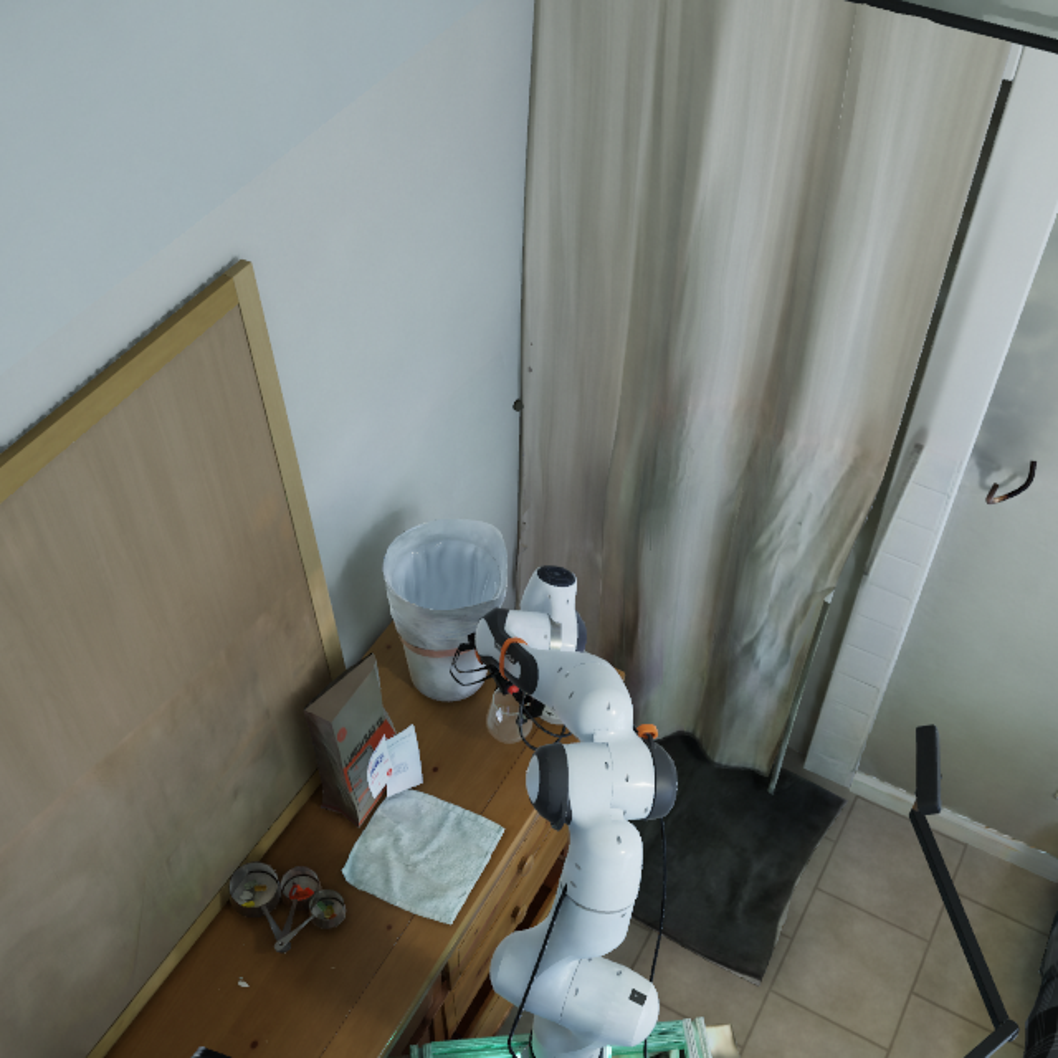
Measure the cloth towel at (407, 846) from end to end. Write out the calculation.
Actual span ≈ 23.3 cm
Endpoints: (367, 826), (476, 881)
Apparent span = sqrt((476 - 367)^2 + (881 - 826)^2) = 122 px
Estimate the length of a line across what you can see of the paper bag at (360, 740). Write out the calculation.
Actual span ≈ 16.0 cm
Endpoints: (314, 749), (396, 734)
Apparent span = sqrt((396 - 314)^2 + (749 - 734)^2) = 83 px
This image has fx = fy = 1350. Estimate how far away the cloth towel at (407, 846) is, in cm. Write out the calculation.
Distance = focal length * actual span / apparent span = 1350 * 23.3 / 122 = 257.8 cm
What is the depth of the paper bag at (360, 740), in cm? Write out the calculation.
Distance = focal length * actual span / apparent span = 1350 * 16.0 / 83 = 260.2 cm
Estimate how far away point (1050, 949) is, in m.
2.80
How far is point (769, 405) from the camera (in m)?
2.79
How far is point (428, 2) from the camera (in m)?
2.11
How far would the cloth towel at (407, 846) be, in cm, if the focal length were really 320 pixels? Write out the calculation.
Distance = focal length * actual span / apparent span = 320 * 23.3 / 122 = 61.1 cm
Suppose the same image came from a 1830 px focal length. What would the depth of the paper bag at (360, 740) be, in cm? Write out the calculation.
Distance = focal length * actual span / apparent span = 1830 * 16.0 / 83 = 352.8 cm
